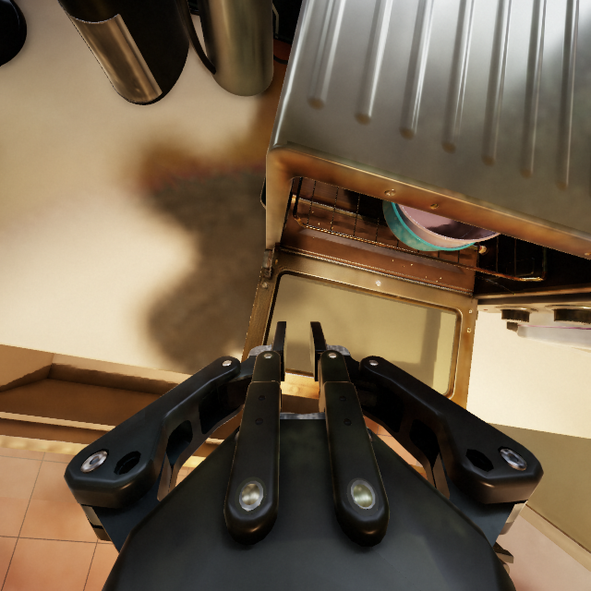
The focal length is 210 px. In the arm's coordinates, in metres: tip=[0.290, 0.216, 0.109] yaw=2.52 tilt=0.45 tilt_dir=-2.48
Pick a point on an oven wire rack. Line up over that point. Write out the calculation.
Oven wire rack: at (311, 227)
Where the gripper would land: (283, 323)
Gap right in the image: about 0.024 m
Gap up in the image: about 0.106 m
Image right, in the arm's axes = (cos(yaw), sin(yaw)) = (cos(2.52), sin(2.52)) = (-0.813, 0.582)
Image up, in the arm's axes = (-sin(yaw), cos(yaw)) = (-0.582, -0.813)
Move = gap right * image right + gap up * image up = 0.024 * (-0.813, 0.582) + 0.106 * (-0.582, -0.813) = (-0.081, -0.072) m
Target = tip + move = (0.290, 0.216) + (-0.081, -0.072) = (0.209, 0.144) m
Length of the move = sqrt((-0.081)^2 + (-0.072)^2) = 0.108 m
Lined up already (within 0.02 m)? 0.108 >= 0.02, so no
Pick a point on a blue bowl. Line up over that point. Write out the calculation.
Blue bowl: at (397, 230)
Where the gripper would land: (283, 323)
Gap right in the image: about 0.112 m
Gap up in the image: about 0.100 m
Image right, in the arm's axes = (cos(yaw), sin(yaw)) = (cos(2.52), sin(2.52)) = (-0.813, 0.582)
Image up, in the arm's axes = (-sin(yaw), cos(yaw)) = (-0.582, -0.813)
Move = gap right * image right + gap up * image up = 0.112 * (-0.813, 0.582) + 0.100 * (-0.582, -0.813) = (-0.149, -0.016) m
Target = tip + move = (0.290, 0.216) + (-0.149, -0.016) = (0.141, 0.200) m
Length of the move = sqrt((-0.149)^2 + (-0.016)^2) = 0.150 m
Lined up already (within 0.02 m)? 0.150 >= 0.02, so no
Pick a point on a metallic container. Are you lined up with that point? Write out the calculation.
Metallic container: at (234, 51)
Where the gripper would land: (283, 323)
Gap right in the image: about -0.076 m
Gap up in the image: about 0.415 m
Image right, in the arm's axes = (cos(yaw), sin(yaw)) = (cos(2.52), sin(2.52)) = (-0.813, 0.582)
Image up, in the arm's axes = (-sin(yaw), cos(yaw)) = (-0.582, -0.813)
Move = gap right * image right + gap up * image up = -0.076 * (-0.813, 0.582) + 0.415 * (-0.582, -0.813) = (-0.180, -0.382) m
Target = tip + move = (0.290, 0.216) + (-0.180, -0.382) = (0.110, -0.166) m
Length of the move = sqrt((-0.180)^2 + (-0.382)^2) = 0.422 m
Lined up (within 0.02 m)? 0.422 >= 0.02, so no
